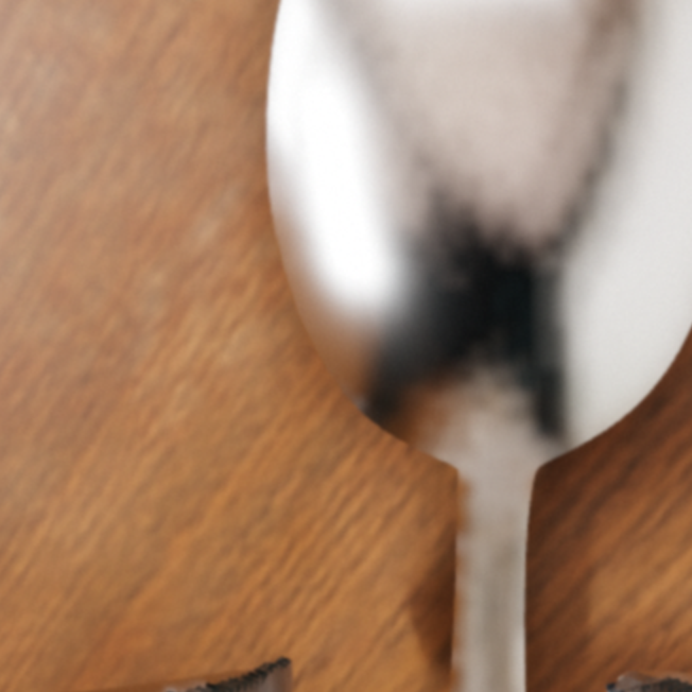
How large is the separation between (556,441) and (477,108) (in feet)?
0.106

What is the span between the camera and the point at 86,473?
0.407 feet

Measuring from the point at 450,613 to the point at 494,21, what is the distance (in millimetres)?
76

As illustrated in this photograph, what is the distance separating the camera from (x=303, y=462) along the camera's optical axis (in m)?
0.122

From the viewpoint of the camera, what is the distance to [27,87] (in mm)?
103

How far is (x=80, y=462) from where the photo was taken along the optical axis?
0.404ft

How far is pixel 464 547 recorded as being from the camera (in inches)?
4.37

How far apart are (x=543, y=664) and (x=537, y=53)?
3.22 inches

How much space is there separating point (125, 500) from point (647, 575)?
62 millimetres

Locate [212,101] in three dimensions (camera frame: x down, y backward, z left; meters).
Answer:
(-0.024, -0.102, 0.013)

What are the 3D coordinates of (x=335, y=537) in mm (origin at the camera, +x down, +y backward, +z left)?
(22, -126, 1)

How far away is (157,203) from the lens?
108 mm

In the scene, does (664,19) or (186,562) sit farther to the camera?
(186,562)

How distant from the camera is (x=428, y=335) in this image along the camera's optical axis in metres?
0.089

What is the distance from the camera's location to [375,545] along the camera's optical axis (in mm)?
127

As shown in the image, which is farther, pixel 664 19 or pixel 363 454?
pixel 363 454

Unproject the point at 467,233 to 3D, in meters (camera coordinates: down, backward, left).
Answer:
(-0.009, -0.085, -0.010)

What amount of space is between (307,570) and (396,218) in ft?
0.187

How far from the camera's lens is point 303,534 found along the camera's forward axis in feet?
0.414
